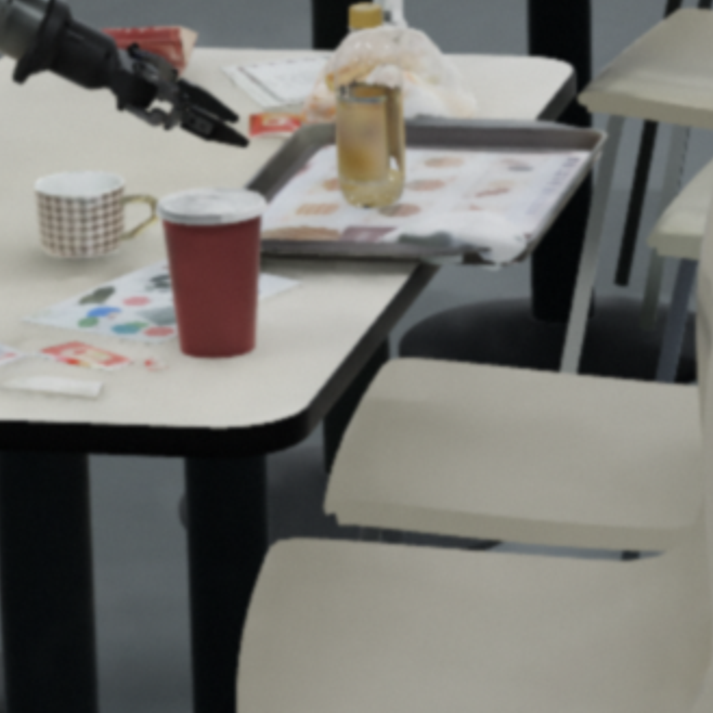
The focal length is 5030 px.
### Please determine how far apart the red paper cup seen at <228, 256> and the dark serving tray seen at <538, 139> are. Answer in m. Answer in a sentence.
It's about 0.68m.

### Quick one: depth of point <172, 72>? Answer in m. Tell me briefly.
Maybe 4.26m.

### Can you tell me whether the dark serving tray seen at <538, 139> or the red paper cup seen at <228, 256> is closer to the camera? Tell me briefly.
Should be the red paper cup.

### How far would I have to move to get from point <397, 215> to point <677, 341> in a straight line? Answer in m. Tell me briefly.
Estimated: 1.09m.

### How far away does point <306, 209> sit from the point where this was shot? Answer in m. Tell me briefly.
4.48m, roughly.

